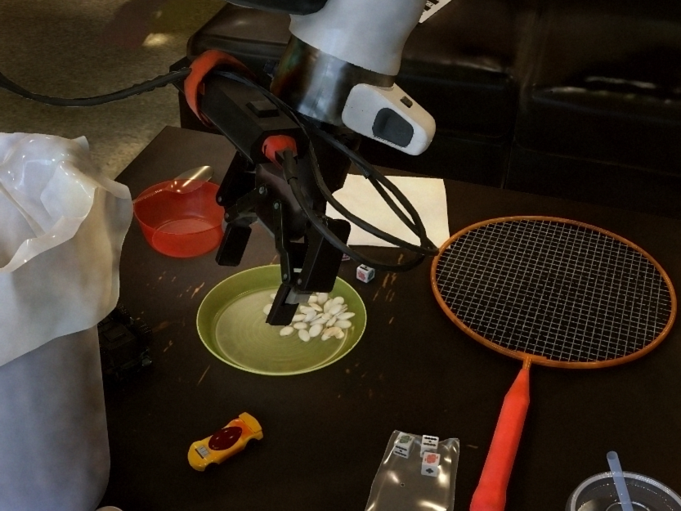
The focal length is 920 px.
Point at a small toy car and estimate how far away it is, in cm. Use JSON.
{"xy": [204, 451], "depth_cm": 86.1}
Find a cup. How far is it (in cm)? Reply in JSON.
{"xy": [625, 499], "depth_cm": 63.6}
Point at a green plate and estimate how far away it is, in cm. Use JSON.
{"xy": [228, 308], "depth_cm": 104.5}
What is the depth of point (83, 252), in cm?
62.3
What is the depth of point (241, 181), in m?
0.781
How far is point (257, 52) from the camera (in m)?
1.660
